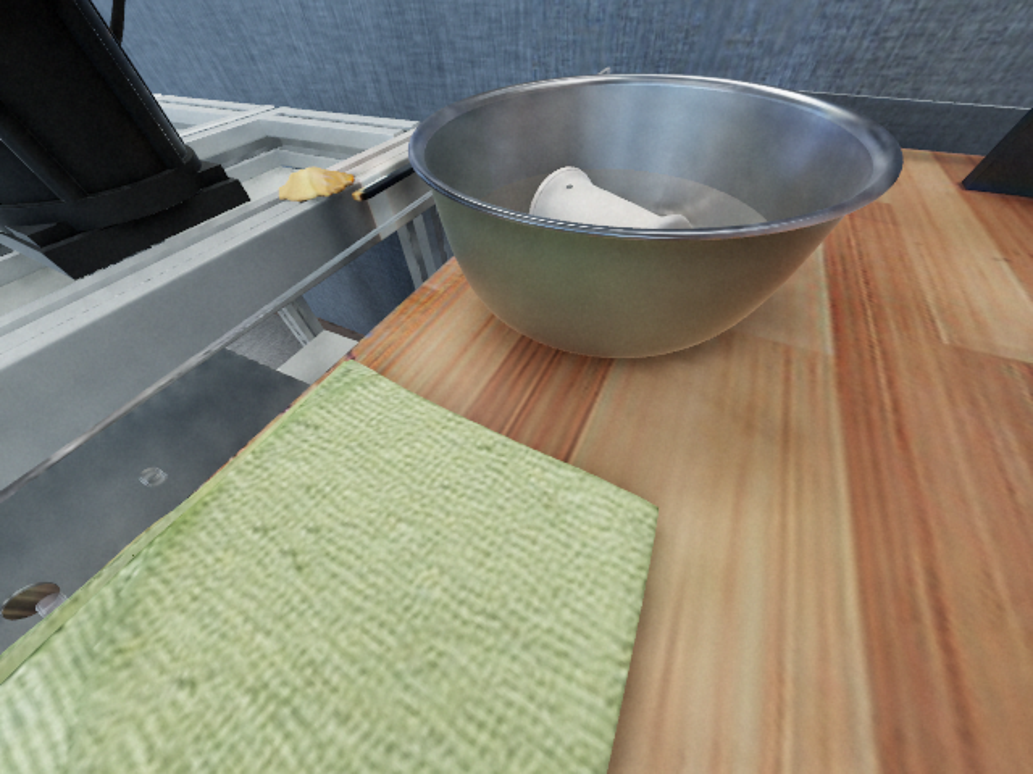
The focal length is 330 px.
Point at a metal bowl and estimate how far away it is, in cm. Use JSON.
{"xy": [814, 170], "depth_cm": 9.7}
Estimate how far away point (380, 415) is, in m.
0.088
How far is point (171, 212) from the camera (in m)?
0.170
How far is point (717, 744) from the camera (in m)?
0.053
